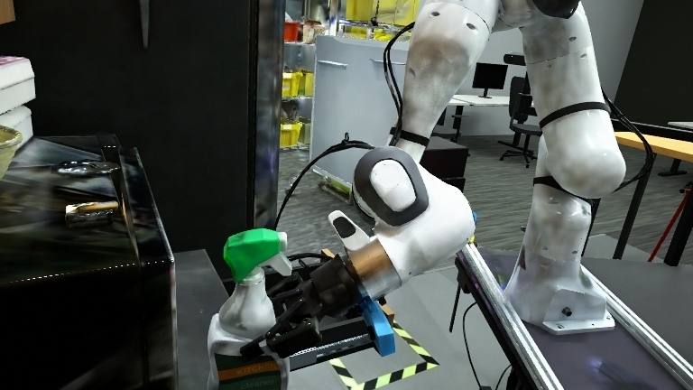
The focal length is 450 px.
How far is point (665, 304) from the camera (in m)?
1.051
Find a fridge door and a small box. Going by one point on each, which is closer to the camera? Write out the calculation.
Fridge door: at (266, 124), depth ≈ 109.0 cm
Small box: at (88, 218), depth ≈ 48.8 cm
Compare the depths: 48.8 < 109.0
Closer to the camera: small box
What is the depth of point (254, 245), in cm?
54.8
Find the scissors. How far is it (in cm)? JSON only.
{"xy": [144, 4], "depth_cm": 87.4}
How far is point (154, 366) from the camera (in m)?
0.477
